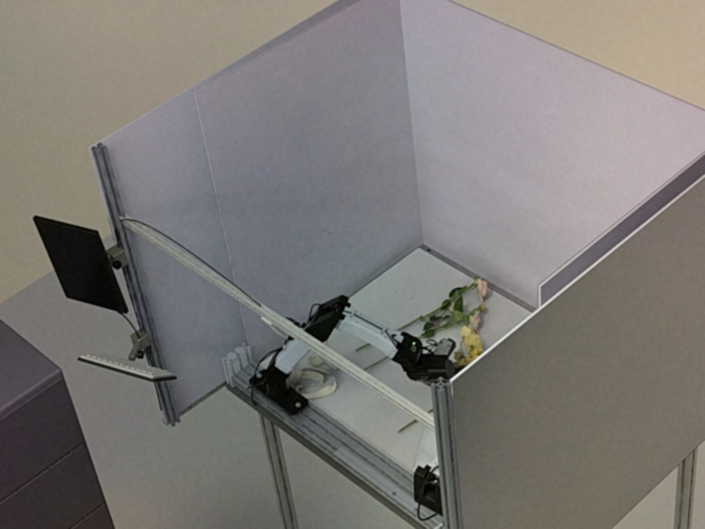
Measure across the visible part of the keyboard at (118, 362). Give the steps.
Physical size ≈ 23.3 cm
Edges: (87, 354), (167, 376)
Size in pixels = √((167 − 87)² + (376 − 354)²) = 83 px
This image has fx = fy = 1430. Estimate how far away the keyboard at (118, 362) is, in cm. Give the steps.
Depth = focal length × physical size / size in pixels = 1430 × 23.3 / 83 = 401.4 cm
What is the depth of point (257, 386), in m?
4.220
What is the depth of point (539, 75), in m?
3.816
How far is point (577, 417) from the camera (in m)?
3.325
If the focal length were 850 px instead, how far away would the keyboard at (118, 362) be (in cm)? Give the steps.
Depth = focal length × physical size / size in pixels = 850 × 23.3 / 83 = 238.6 cm
